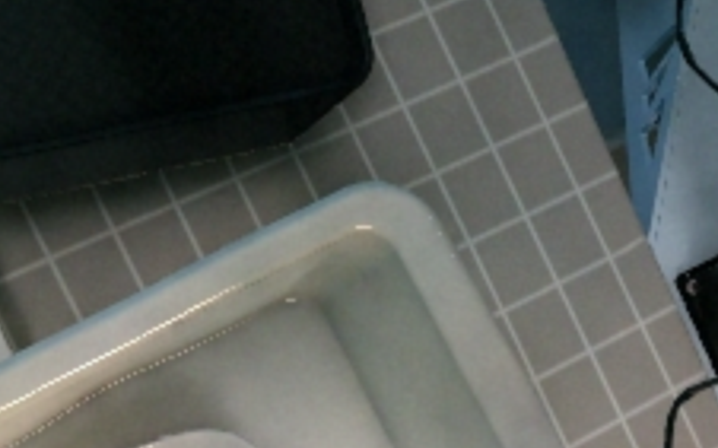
The surface at column 227, row 176 lies at roughly 0.761 m from the camera.
Straight-line distance, the surface at column 570, row 201 to the surface at column 277, row 411: 0.234 m.
The depth of the surface at column 4, row 233 is 0.723 m.
The estimated distance from the surface at column 227, row 176 to the surface at column 4, row 233 is 0.131 m.
Of the surface at column 220, row 268 and the surface at column 277, row 411, the camera is farther from the surface at column 277, row 411.
In camera coordinates, the surface at column 331, row 141 has a depth of 0.781 m.
